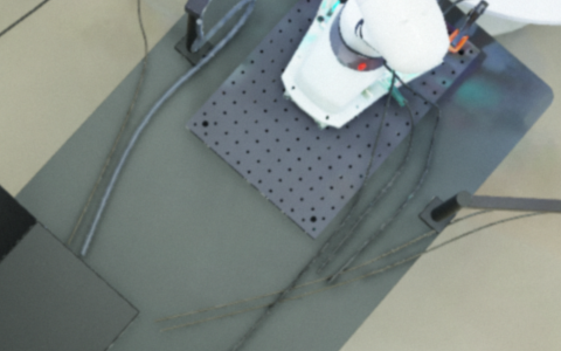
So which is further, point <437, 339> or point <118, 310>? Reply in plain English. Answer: Of point <437, 339> and point <118, 310>, the one sitting further away is point <437, 339>.
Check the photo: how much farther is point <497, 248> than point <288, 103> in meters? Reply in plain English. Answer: Depth-wise, point <497, 248> exceeds point <288, 103> by 0.84 metres.
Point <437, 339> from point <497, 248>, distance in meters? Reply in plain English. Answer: Taking depth into account, point <437, 339> and point <497, 248> are 0.27 metres apart.
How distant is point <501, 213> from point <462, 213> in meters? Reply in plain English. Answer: distance from point <462, 213> to point <501, 213> is roughly 0.10 metres
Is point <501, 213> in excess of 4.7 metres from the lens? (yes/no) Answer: no
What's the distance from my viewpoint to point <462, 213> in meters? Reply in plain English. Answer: The scene depth at point <462, 213> is 3.17 metres.
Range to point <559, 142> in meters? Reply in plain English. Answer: The distance between the lens and point <559, 142> is 3.22 metres.
